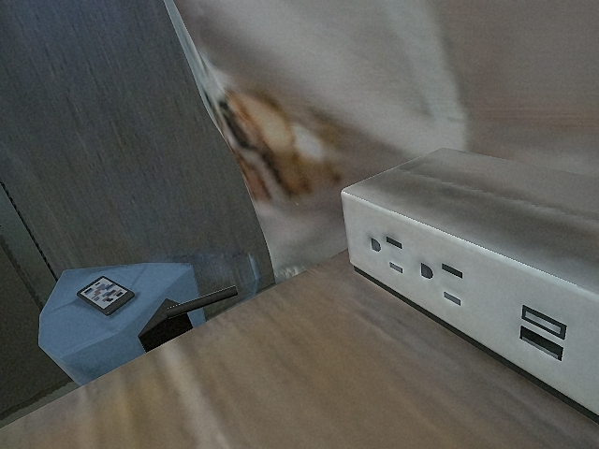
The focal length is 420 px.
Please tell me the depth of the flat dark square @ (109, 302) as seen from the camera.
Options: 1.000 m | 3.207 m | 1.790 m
1.000 m
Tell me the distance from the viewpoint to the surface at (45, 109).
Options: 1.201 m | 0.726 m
1.201 m
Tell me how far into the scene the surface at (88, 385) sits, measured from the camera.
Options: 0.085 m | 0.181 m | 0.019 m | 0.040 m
0.181 m
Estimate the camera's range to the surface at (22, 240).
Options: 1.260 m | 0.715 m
1.260 m
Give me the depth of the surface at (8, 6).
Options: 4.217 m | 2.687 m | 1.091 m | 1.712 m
1.091 m
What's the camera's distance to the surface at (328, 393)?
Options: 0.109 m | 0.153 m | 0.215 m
0.153 m
